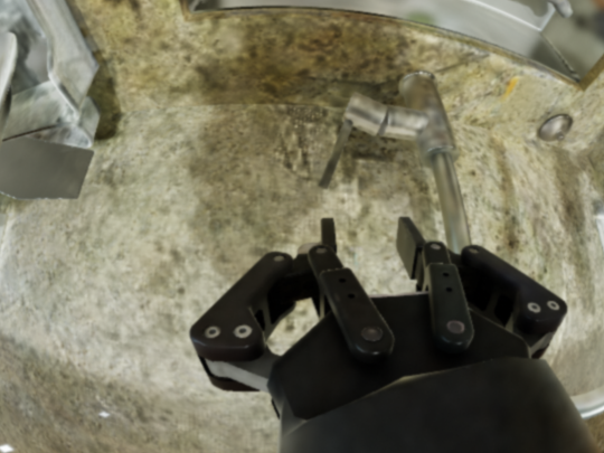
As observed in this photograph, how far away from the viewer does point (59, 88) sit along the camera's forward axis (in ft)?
0.540

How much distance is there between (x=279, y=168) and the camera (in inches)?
11.64

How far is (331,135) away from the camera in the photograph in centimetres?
31.5

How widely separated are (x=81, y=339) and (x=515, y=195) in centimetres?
54.6

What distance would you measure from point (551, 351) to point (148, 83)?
0.597 meters

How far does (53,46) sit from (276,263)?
26.1 centimetres

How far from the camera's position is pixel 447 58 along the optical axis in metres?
0.243

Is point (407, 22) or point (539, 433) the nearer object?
point (539, 433)

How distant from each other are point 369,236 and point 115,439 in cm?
33.7

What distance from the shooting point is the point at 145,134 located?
30.6 cm

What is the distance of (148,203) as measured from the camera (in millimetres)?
274

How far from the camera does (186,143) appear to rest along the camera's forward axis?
0.303 meters

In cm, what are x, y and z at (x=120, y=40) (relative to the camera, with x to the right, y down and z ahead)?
(-19.8, -19.5, 21.4)

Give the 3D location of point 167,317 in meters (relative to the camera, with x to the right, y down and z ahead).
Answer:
(-0.126, 0.085, 0.236)

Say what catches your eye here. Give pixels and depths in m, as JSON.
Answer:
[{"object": "faucet handle", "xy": [371, 114], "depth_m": 0.241}, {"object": "sink stopper", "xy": [546, 133], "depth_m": 0.312}]

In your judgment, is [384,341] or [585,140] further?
[585,140]

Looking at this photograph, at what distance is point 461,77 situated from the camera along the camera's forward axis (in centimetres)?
26.5

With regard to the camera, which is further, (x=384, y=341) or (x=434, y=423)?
(x=384, y=341)
